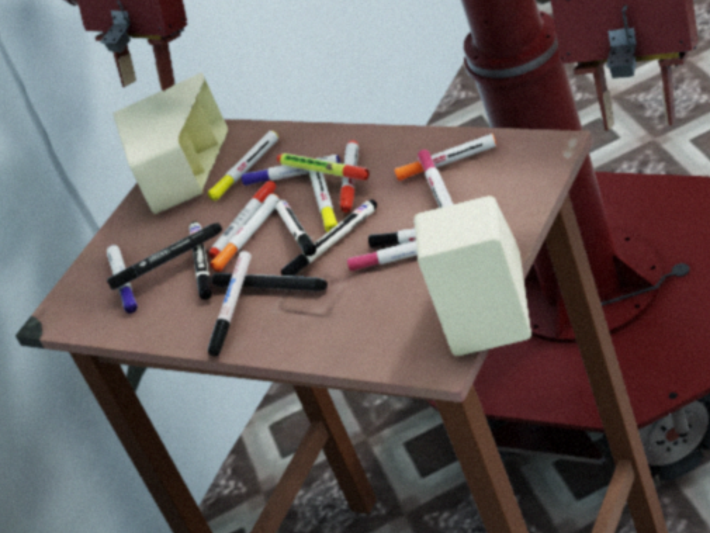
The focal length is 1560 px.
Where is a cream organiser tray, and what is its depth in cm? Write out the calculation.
Pixel: (487, 311)
Edge pixels: (455, 204), (491, 348)
Apparent size = sqrt((491 - 455)^2 + (348 - 204)^2) = 148 px
Actual size ≈ 16.2 cm
Depth = focal length * actual size / apparent size = 1560 * 16.2 / 148 = 170.8 cm
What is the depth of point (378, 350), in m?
1.699
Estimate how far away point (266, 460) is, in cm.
271.1
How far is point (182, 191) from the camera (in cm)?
201.4
